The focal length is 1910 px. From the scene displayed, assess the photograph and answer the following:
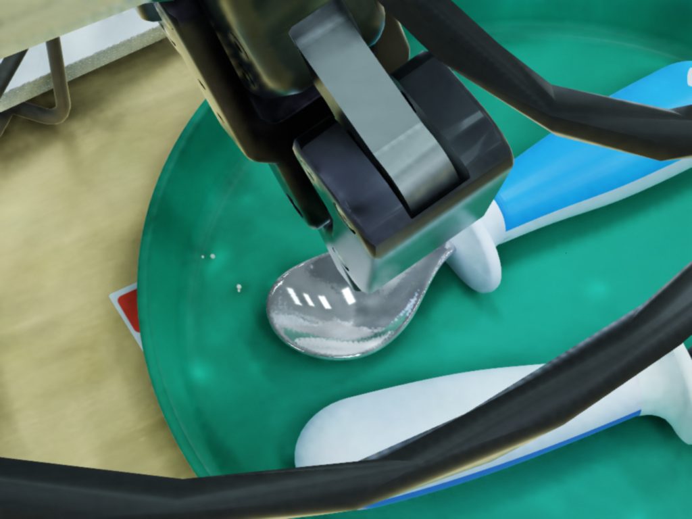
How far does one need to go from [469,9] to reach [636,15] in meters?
0.04

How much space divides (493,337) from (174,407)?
0.245ft

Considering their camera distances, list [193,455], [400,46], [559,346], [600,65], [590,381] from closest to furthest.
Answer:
[590,381] → [400,46] → [193,455] → [559,346] → [600,65]

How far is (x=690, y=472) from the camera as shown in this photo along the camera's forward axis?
400 millimetres

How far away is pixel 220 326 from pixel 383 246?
0.13 meters

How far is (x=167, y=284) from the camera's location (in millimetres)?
415

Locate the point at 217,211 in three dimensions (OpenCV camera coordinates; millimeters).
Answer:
(-29, -11, 436)

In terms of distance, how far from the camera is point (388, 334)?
411 millimetres

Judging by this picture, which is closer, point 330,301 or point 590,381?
point 590,381

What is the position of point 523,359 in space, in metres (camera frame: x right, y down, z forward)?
(0.039, 0.022, 0.415)

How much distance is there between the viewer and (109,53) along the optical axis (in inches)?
17.87

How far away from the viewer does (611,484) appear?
398 mm

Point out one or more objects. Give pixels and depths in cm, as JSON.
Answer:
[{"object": "black wire rack", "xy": [56, 115], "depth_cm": 44.9}]

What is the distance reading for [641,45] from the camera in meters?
0.47

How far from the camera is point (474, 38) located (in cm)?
21.2

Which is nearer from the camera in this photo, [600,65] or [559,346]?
[559,346]

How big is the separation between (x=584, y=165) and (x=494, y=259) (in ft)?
0.11

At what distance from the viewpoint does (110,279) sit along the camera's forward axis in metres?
0.43
